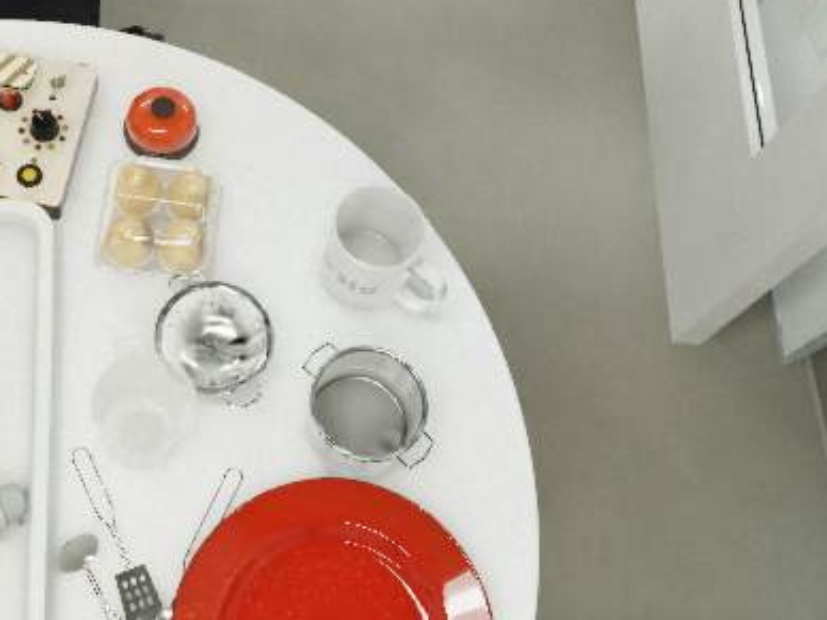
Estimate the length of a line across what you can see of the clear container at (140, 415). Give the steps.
Actual span ≈ 9.4 cm
Edges: (129, 468), (155, 354)
Span in pixels = sqrt((155 - 129)^2 + (468 - 354)^2) = 117 px
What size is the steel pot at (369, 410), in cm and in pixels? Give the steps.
Actual span ≈ 10.4 cm
Edges: (366, 345), (371, 472)
Span in pixels = sqrt((371 - 366)^2 + (472 - 345)^2) = 127 px
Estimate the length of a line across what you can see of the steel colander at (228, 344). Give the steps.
Actual span ≈ 10.1 cm
Edges: (155, 321), (270, 358)
Span in pixels = sqrt((270 - 155)^2 + (358 - 321)^2) = 121 px
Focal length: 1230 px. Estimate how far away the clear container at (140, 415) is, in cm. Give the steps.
Depth = focal length * actual span / span in pixels = 1230 * 9.4 / 117 = 98.8 cm
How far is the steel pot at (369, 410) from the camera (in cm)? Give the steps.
Depth = focal length * actual span / span in pixels = 1230 * 10.4 / 127 = 100.7 cm
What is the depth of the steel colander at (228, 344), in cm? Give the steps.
Depth = focal length * actual span / span in pixels = 1230 * 10.1 / 121 = 102.7 cm
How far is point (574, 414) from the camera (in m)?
1.88
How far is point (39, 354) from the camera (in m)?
1.02
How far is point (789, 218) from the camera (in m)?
1.61
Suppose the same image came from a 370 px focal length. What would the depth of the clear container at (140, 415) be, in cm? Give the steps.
Depth = focal length * actual span / span in pixels = 370 * 9.4 / 117 = 29.7 cm
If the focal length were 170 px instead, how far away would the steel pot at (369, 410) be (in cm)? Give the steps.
Depth = focal length * actual span / span in pixels = 170 * 10.4 / 127 = 13.9 cm
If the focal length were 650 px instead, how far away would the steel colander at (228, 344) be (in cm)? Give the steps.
Depth = focal length * actual span / span in pixels = 650 * 10.1 / 121 = 54.3 cm
